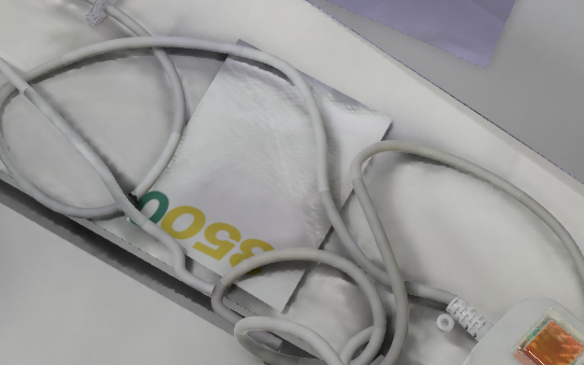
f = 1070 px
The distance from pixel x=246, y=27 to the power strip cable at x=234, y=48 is 3.5 cm.
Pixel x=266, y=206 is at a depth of 69.6 cm.
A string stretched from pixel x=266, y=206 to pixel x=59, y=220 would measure 20.5 cm.
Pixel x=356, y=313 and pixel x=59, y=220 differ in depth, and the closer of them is pixel x=356, y=313.
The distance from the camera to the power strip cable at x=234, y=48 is 72.8 cm.
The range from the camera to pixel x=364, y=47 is 74.7 cm.
